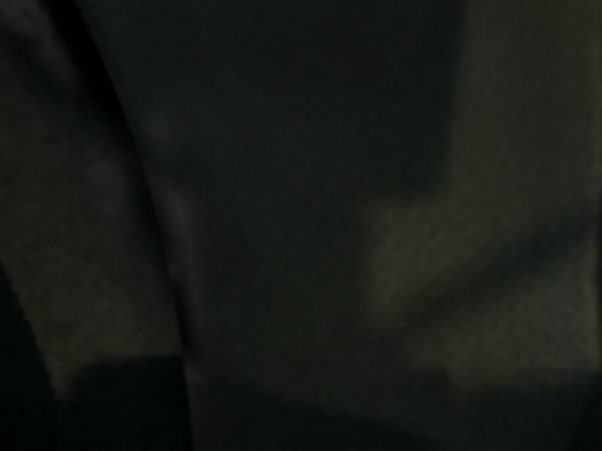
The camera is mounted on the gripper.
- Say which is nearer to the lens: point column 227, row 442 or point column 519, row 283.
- Point column 519, row 283 is closest.
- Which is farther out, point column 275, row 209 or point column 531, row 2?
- I'd go with point column 275, row 209.
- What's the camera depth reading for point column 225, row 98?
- 0.096 m or so.
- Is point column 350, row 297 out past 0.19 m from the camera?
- no
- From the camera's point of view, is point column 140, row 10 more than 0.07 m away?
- yes
